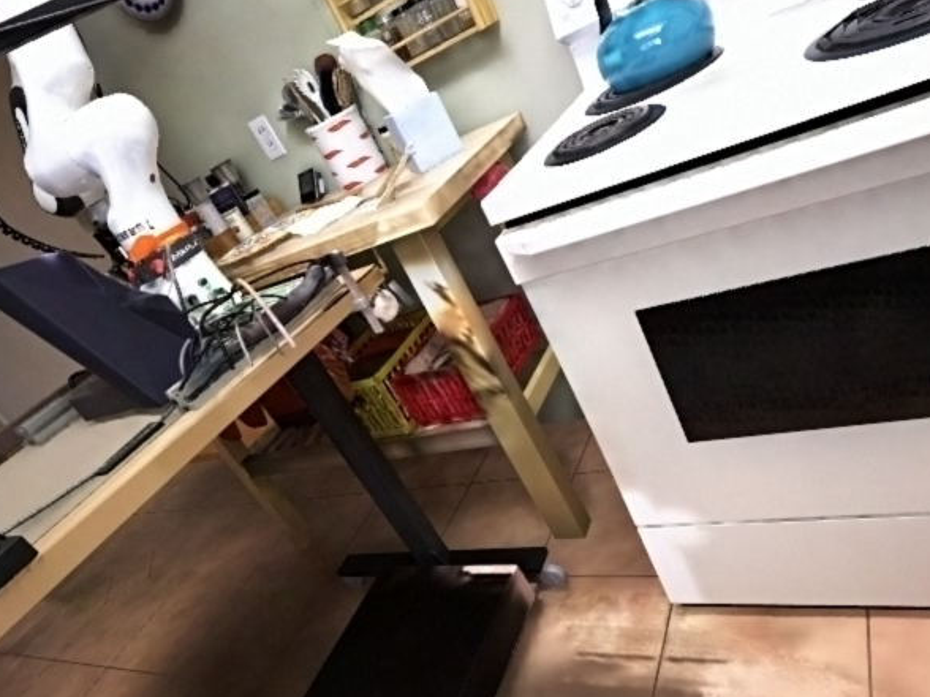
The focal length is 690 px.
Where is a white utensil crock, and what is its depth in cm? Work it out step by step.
Pixel: (348, 154)
Endpoints: (325, 162), (371, 137)
Size in the image = √((371 - 325)² + (162 - 137)²) = 52 px
True size ≈ 13.1 cm
Distance = focal length × true size / size in the image = 690 × 13.1 / 52 = 173.8 cm
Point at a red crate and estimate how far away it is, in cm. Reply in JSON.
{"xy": [443, 391], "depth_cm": 165.1}
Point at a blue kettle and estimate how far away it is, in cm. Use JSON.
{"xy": [644, 51], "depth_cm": 108.0}
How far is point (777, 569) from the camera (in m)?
1.217
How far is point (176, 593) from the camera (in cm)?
238.9
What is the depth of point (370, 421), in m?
1.784
